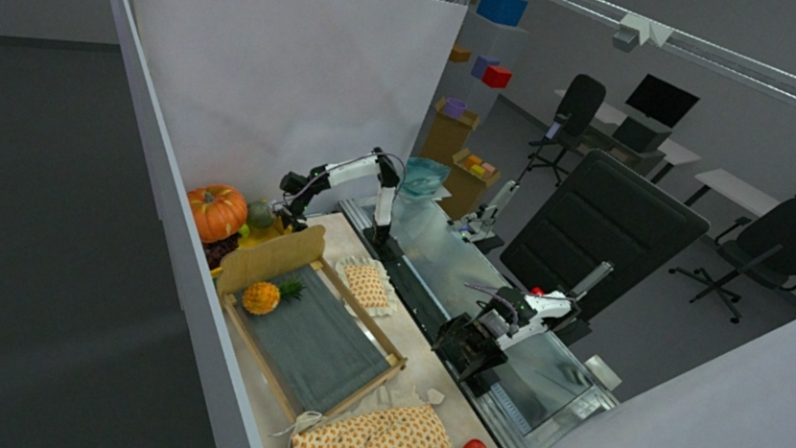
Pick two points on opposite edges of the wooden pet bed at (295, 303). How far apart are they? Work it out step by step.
Physical size ≈ 52.6 cm
Opposite edges: (260, 243), (354, 400)
Size in pixels = √((354 − 260)² + (400 − 243)²) = 183 px
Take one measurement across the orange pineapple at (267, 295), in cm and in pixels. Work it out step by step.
Physical size ≈ 19.8 cm
Opposite edges: (243, 304), (301, 284)
Size in pixels = √((301 − 243)² + (304 − 284)²) = 61 px
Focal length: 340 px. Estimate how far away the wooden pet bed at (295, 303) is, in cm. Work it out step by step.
Depth = focal length × physical size / size in pixels = 340 × 52.6 / 183 = 97.7 cm
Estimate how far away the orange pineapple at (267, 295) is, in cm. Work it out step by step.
Depth = focal length × physical size / size in pixels = 340 × 19.8 / 61 = 110.4 cm
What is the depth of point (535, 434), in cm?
110.9
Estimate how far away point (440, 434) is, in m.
0.97
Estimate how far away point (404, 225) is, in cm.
166.7
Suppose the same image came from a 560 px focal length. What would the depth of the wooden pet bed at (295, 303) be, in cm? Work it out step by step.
Depth = focal length × physical size / size in pixels = 560 × 52.6 / 183 = 161.0 cm
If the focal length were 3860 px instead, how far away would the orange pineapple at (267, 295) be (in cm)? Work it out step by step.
Depth = focal length × physical size / size in pixels = 3860 × 19.8 / 61 = 1252.9 cm
